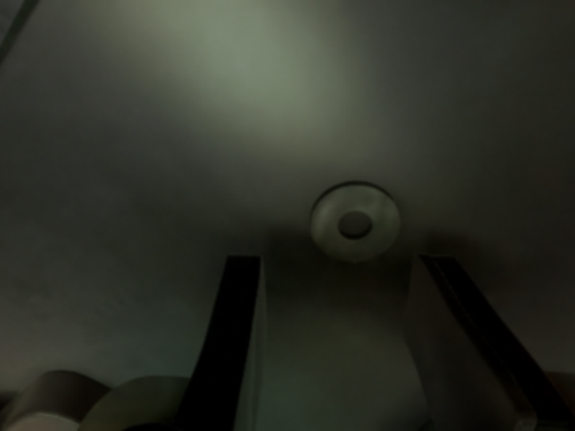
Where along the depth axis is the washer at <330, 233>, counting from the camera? approximately 79 millimeters
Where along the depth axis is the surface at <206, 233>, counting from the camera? approximately 83 millimeters
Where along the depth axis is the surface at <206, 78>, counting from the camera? approximately 65 millimeters
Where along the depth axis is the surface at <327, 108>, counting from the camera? approximately 68 millimeters
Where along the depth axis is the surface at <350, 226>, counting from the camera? approximately 81 millimeters
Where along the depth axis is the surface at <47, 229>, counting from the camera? approximately 83 millimeters
